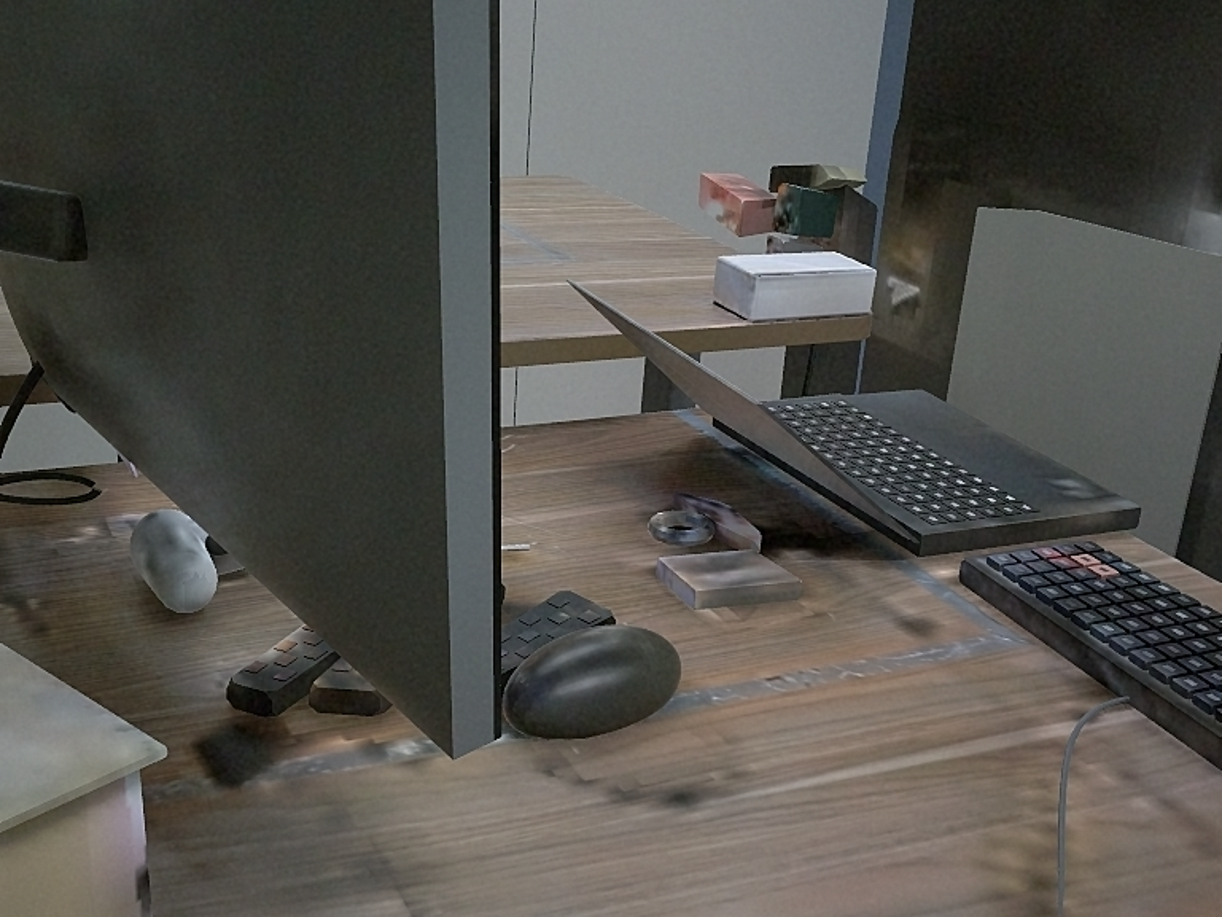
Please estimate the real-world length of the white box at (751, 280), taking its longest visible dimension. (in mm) ~156 mm.
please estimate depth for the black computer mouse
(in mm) ~808 mm.
